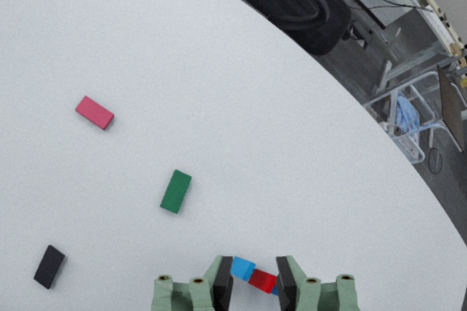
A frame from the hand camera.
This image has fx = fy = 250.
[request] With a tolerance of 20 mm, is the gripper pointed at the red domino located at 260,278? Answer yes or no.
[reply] no
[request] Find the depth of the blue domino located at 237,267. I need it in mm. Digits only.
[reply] 257
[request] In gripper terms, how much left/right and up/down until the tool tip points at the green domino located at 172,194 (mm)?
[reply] left: 87, then up: 48
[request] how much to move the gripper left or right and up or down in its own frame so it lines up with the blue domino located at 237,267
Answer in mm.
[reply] left: 18, then down: 31
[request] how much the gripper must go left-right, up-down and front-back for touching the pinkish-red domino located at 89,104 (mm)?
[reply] left: 182, then up: 146, then forward: 54
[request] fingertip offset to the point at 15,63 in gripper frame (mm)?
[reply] left: 300, then up: 208, then forward: 18
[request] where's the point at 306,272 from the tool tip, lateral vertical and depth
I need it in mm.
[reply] right: 72, then down: 68, then forward: 141
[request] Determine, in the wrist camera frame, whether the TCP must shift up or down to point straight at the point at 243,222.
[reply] up
